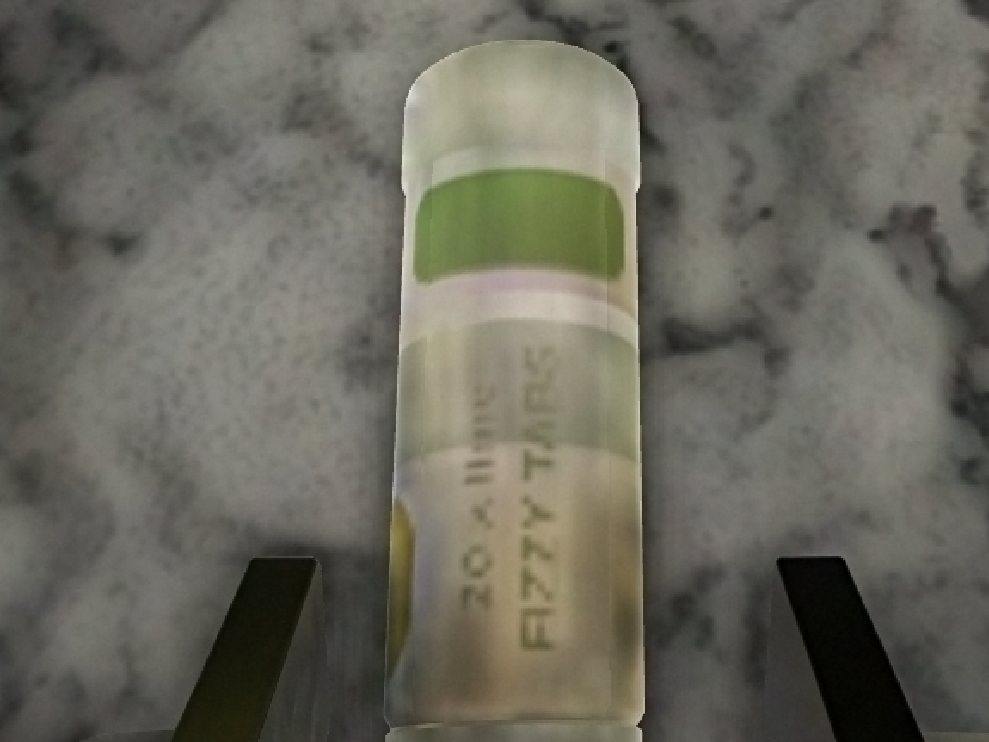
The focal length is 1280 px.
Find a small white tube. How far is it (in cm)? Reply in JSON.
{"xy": [515, 713], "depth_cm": 12.7}
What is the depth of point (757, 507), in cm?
16.3
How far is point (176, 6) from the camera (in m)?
0.193
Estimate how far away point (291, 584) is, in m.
0.126
